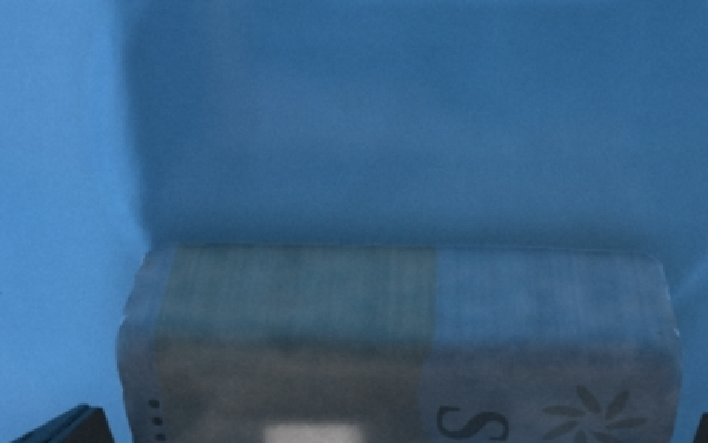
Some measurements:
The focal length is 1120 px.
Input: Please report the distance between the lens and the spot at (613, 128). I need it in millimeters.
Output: 128
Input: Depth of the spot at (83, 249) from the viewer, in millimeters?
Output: 146
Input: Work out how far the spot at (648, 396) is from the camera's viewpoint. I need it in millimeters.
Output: 128
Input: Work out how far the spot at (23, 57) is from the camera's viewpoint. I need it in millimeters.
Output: 128
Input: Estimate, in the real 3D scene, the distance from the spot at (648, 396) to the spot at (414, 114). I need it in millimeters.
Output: 42
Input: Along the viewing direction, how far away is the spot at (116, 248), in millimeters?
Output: 146
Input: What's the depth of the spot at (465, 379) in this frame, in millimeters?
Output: 127
